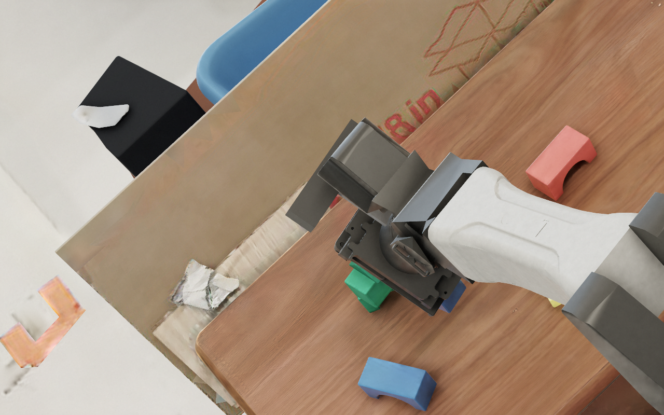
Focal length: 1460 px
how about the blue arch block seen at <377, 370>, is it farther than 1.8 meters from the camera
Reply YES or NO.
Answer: NO.
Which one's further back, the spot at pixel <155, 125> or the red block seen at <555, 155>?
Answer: The spot at pixel <155, 125>.
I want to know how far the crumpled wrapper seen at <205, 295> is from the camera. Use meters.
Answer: 1.45 meters.
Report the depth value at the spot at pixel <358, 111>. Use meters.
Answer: 1.45 meters.
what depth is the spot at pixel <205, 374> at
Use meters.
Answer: 1.50 meters.
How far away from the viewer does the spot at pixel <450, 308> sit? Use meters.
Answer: 1.28 meters.
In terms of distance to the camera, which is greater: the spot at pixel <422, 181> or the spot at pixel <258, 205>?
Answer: The spot at pixel <258, 205>.
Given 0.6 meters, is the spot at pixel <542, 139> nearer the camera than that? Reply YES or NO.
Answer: NO.
